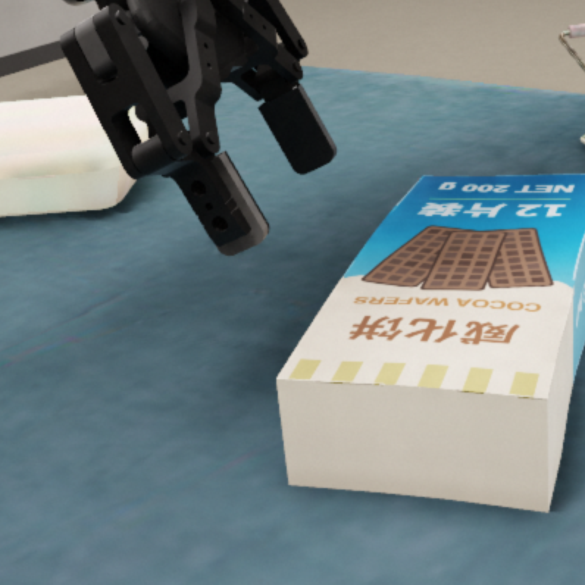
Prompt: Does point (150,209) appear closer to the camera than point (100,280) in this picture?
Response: No.

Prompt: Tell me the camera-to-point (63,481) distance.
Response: Around 16.8 in.

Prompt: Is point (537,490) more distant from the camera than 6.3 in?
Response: Yes.

